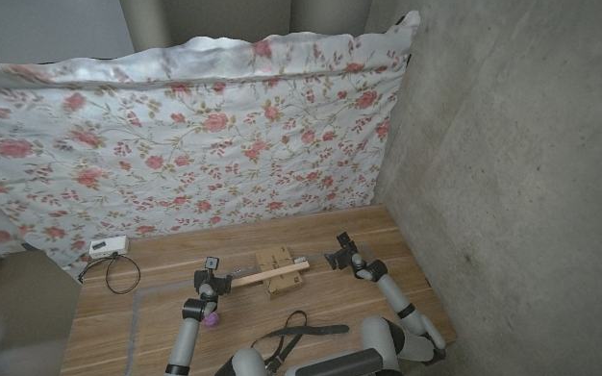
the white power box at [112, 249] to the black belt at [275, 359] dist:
0.84 m
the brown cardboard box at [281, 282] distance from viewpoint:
1.28 m
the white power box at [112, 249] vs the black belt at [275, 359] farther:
the white power box
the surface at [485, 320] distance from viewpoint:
1.12 m
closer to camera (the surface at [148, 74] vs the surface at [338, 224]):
the surface at [148, 74]
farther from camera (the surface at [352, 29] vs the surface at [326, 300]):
the surface at [352, 29]
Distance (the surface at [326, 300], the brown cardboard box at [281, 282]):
0.21 m
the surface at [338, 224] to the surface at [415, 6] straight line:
1.07 m
